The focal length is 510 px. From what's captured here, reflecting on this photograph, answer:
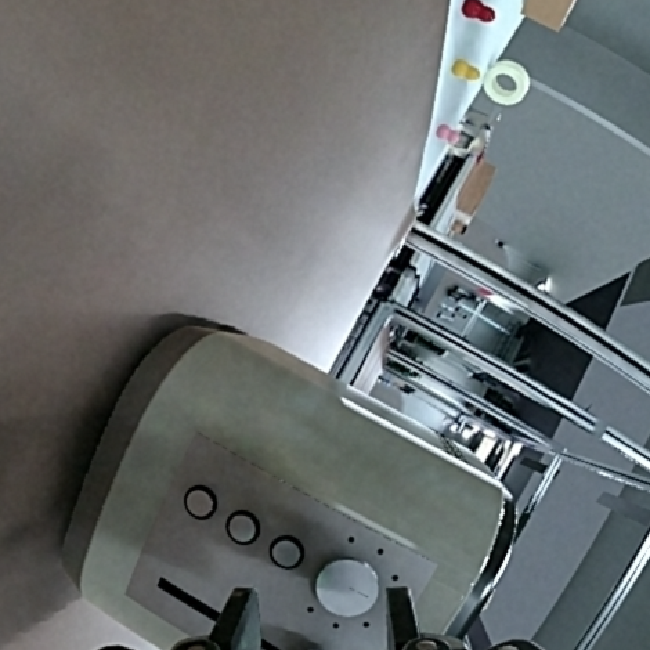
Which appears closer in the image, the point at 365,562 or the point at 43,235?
the point at 43,235

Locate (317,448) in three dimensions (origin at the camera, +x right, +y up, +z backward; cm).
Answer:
(-0.3, -4.6, -18.6)

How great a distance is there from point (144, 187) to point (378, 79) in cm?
22.2

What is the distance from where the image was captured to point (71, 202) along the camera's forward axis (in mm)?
131

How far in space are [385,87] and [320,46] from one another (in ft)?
0.455

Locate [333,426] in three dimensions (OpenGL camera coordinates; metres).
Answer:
(0.003, -0.040, -0.194)

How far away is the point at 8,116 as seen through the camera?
9.5 cm

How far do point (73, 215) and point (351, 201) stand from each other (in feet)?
1.060

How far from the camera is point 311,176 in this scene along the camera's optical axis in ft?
1.016

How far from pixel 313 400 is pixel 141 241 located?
92 millimetres

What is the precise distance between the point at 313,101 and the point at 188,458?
18.6 centimetres

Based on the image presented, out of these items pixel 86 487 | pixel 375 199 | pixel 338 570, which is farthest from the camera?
pixel 375 199

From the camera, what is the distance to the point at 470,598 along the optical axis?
0.543ft

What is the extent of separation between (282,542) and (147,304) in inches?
4.32

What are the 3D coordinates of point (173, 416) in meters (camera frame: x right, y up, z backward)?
(-0.059, -0.034, -0.187)

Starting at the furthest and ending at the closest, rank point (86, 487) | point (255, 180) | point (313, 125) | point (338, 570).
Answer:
point (313, 125) > point (255, 180) > point (86, 487) > point (338, 570)

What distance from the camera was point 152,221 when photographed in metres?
0.177

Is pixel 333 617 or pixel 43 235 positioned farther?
pixel 333 617

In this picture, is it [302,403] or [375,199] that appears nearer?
[302,403]

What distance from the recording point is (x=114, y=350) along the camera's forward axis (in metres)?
0.192

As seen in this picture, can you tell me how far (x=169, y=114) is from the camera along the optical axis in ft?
0.500

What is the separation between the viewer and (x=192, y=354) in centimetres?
20.2

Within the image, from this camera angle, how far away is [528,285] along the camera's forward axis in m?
0.824
